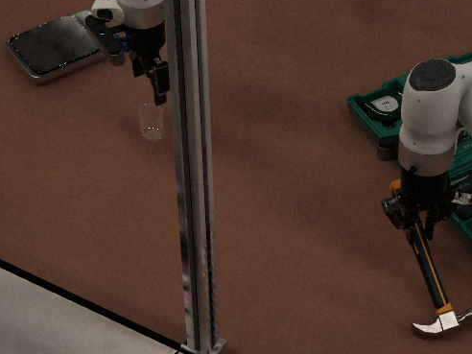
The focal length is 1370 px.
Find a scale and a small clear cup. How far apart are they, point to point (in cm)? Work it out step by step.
Scale: at (40, 57), depth: about 275.6 cm
Small clear cup: at (152, 130), depth: about 259.1 cm
Offset in the image plane: about 28.5 cm
Depth offset = 275.6 - 259.1 = 16.5 cm
Total distance = sqrt(offset in the image plane^2 + depth offset^2) = sqrt(28.5^2 + 16.5^2) = 32.9 cm
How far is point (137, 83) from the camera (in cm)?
273.9
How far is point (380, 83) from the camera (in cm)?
274.5
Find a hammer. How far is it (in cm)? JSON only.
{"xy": [443, 318], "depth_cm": 226.7}
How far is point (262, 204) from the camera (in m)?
2.496
